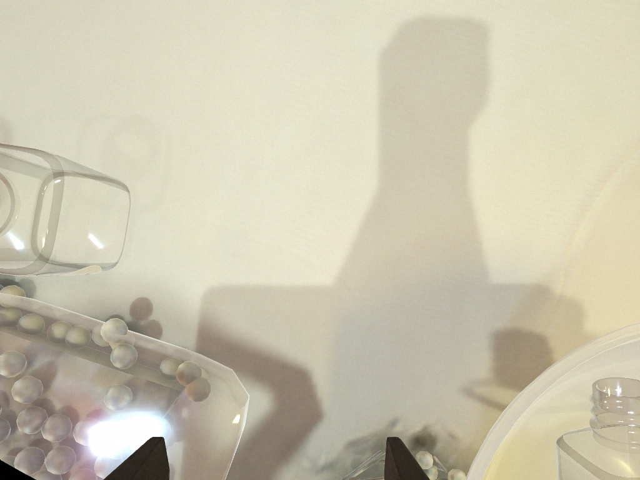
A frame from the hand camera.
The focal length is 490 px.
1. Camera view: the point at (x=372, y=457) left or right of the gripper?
right
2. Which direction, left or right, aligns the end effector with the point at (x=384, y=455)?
right
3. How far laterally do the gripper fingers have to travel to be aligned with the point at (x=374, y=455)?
2.7 centimetres to the right
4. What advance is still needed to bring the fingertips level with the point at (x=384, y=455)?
1.5 centimetres
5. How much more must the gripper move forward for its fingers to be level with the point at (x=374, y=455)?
1.5 centimetres
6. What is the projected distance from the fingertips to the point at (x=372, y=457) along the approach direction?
1.4 centimetres
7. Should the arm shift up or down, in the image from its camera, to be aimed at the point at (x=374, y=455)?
down
